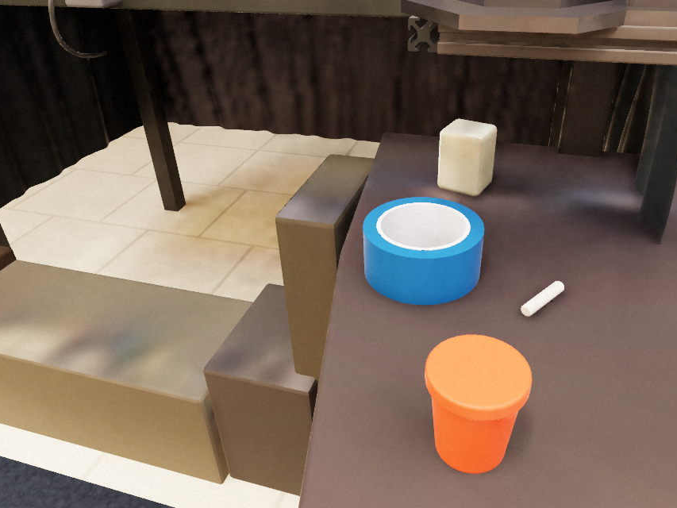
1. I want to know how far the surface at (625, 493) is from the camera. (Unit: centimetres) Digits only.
31.3
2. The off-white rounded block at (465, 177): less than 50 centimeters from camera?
no
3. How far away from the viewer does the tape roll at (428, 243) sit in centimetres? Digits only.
53.0
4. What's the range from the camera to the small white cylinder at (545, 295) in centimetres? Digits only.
44.9
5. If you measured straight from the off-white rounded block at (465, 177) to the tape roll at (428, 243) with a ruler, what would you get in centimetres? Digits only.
11.5
